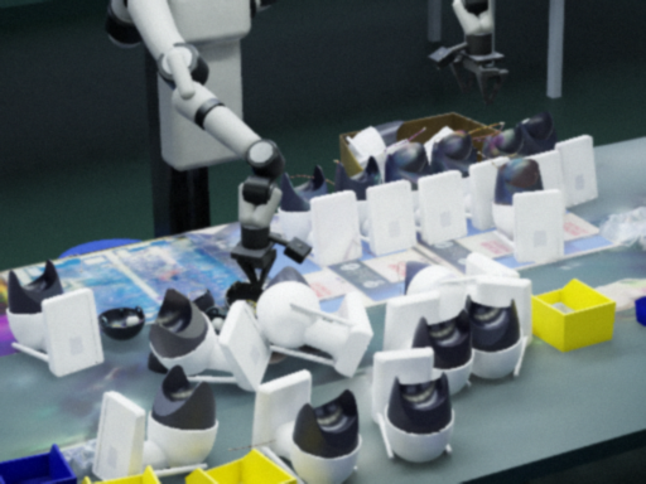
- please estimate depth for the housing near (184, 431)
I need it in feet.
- 10.4 feet.
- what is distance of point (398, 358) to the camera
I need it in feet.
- 10.8 feet.
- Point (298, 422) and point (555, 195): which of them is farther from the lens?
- Point (555, 195).
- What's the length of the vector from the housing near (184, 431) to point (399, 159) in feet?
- 3.8 feet.
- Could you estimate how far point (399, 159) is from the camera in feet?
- 13.6 feet.
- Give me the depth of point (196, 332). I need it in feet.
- 11.3 feet.
